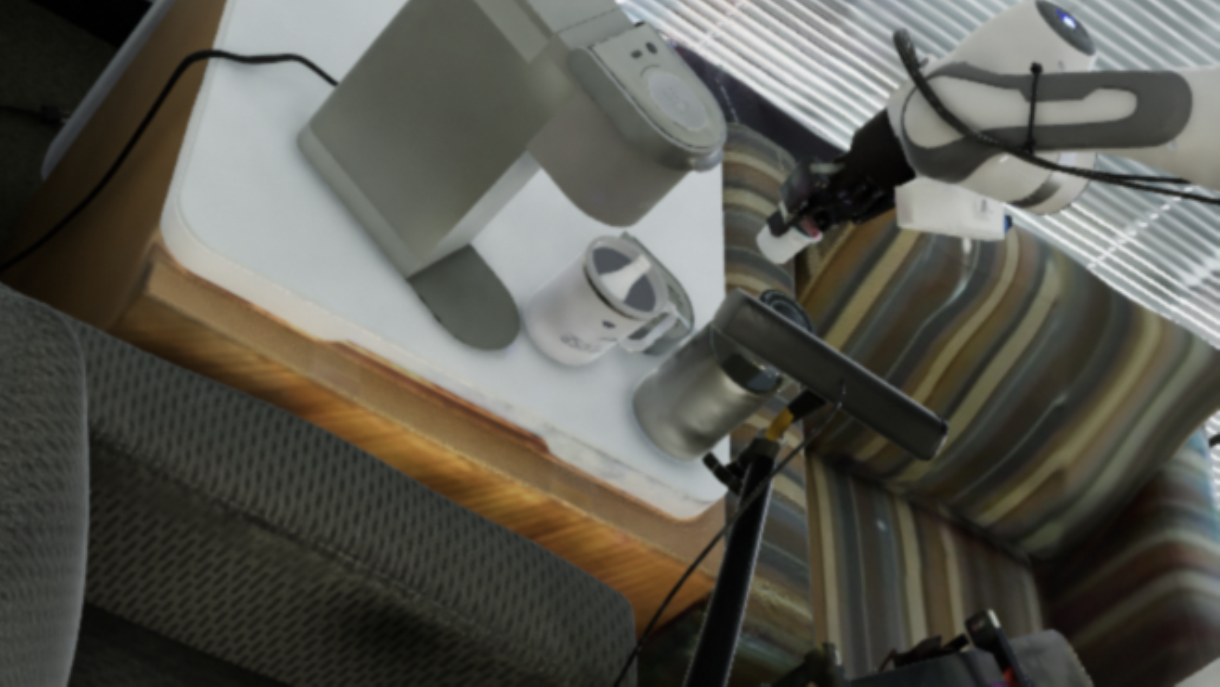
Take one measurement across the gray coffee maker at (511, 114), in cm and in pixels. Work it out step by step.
Real size ≈ 31.0 cm
Edges: (370, 237), (627, 16)
Size in pixels = √((627 - 370)² + (237 - 16)²) = 339 px
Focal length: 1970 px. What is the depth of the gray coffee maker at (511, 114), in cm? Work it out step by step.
Depth = focal length · real size / size in pixels = 1970 · 31.0 / 339 = 180.1 cm
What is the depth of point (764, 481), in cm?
126.0
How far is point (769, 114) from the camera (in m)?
2.776
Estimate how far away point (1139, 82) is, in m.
1.499
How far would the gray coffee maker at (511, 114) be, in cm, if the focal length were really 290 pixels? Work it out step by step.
Depth = focal length · real size / size in pixels = 290 · 31.0 / 339 = 26.5 cm
